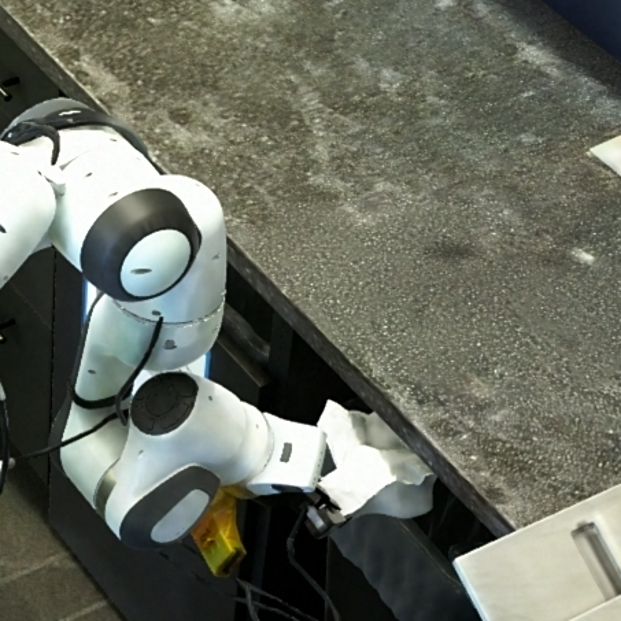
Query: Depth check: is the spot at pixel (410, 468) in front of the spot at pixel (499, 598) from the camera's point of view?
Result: nope
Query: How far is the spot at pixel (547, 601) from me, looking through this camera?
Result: 6.9ft
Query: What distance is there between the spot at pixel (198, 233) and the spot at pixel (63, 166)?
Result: 0.4ft
